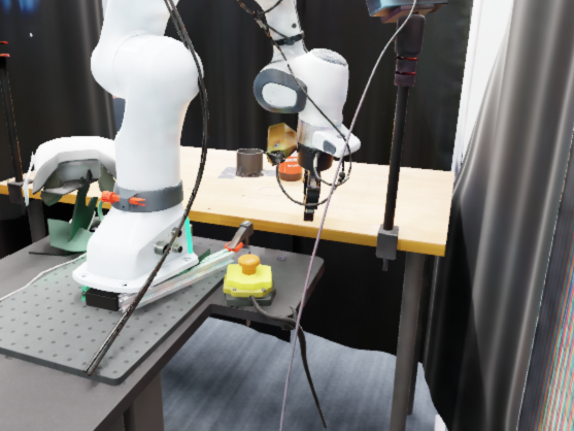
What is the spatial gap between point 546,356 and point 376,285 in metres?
1.02

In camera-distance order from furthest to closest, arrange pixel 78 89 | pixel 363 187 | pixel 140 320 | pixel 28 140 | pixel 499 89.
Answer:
pixel 78 89, pixel 28 140, pixel 363 187, pixel 499 89, pixel 140 320

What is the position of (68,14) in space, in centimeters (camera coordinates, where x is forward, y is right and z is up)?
(175.5, -71.4, 65.5)

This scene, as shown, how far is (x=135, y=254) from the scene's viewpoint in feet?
2.87

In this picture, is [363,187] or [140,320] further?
[363,187]

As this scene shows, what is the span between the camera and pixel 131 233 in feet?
2.92

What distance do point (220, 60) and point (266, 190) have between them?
79.9 centimetres

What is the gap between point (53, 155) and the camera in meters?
1.07

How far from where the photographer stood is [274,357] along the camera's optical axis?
2.24 meters

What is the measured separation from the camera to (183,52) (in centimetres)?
81.1

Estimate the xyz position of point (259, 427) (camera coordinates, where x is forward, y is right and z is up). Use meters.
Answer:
(1.868, -0.094, -0.710)

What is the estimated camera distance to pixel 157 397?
0.81 m

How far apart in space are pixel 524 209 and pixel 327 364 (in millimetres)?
1237

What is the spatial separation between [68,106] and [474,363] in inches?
58.39

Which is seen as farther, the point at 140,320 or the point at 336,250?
the point at 336,250

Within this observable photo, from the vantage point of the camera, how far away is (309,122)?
3.476ft

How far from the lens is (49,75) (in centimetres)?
170.8
